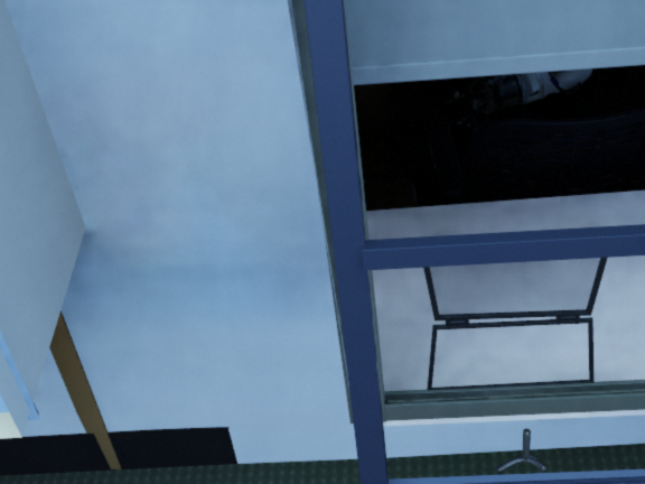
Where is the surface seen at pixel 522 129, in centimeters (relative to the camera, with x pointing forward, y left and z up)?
(188.2, -38.5, 21.7)

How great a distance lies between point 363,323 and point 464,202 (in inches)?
38.56

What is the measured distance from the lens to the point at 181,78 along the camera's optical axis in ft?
5.580

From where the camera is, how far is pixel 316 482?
2.341 metres

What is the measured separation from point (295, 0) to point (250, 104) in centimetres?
70.2

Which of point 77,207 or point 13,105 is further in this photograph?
point 77,207

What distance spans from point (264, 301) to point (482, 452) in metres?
0.701

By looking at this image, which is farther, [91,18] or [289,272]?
[289,272]

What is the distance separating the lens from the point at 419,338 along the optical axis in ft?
5.258

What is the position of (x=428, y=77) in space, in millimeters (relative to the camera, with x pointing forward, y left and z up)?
(1207, -130, 202)

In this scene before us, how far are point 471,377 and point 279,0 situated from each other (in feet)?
2.219

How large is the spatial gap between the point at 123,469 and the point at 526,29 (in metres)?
1.677

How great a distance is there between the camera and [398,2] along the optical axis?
1146mm

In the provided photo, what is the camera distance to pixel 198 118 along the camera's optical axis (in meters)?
1.753

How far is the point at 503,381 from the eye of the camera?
151.3 centimetres

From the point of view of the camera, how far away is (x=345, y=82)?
0.980 metres

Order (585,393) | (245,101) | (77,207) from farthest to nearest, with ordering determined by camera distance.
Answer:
(77,207), (245,101), (585,393)

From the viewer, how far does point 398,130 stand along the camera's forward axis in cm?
342.5

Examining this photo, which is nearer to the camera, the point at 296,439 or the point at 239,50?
the point at 239,50

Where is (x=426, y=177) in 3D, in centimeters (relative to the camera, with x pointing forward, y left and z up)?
(302.4, -32.0, 19.9)

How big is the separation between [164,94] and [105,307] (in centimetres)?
55.7

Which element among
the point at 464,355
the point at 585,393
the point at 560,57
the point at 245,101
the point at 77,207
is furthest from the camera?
the point at 77,207

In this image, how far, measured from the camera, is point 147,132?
5.834 feet
